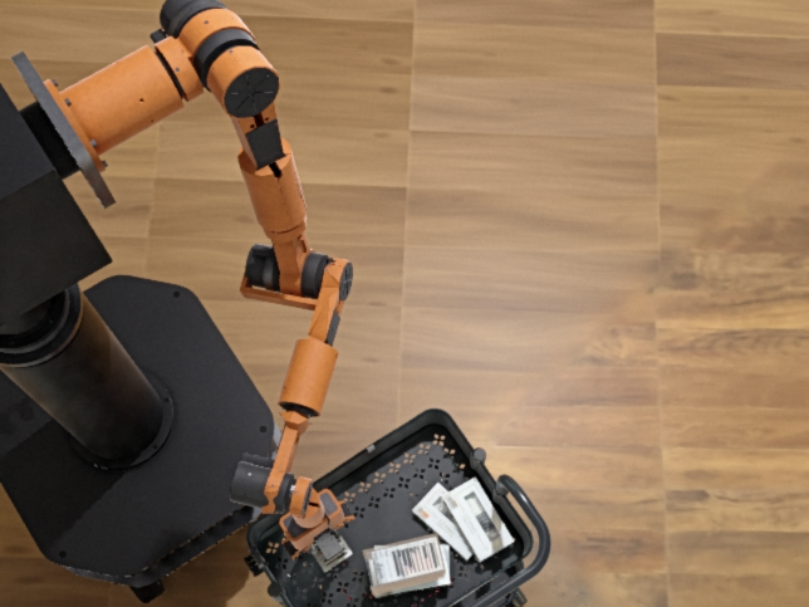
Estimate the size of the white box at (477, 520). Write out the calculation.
Real span ≈ 11.9 cm
Edges: (457, 487), (497, 552)
Apparent span = √((497 - 457)² + (552 - 487)²) = 76 px
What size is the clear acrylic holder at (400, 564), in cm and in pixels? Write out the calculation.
Real span ≈ 11.1 cm
Edges: (368, 572), (442, 555)
Apparent span = √((442 - 368)² + (572 - 555)²) = 76 px
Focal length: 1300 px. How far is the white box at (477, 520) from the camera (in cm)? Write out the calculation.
Depth = focal length × real span / apparent span = 1300 × 11.9 / 76 = 203.6 cm
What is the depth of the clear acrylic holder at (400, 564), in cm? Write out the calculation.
Depth = focal length × real span / apparent span = 1300 × 11.1 / 76 = 189.9 cm
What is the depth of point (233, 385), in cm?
238.0
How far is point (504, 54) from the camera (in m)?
3.056
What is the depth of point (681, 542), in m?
2.728
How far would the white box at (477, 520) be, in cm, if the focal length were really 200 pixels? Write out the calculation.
Depth = focal length × real span / apparent span = 200 × 11.9 / 76 = 31.3 cm
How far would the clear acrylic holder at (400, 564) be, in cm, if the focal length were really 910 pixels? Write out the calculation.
Depth = focal length × real span / apparent span = 910 × 11.1 / 76 = 132.9 cm
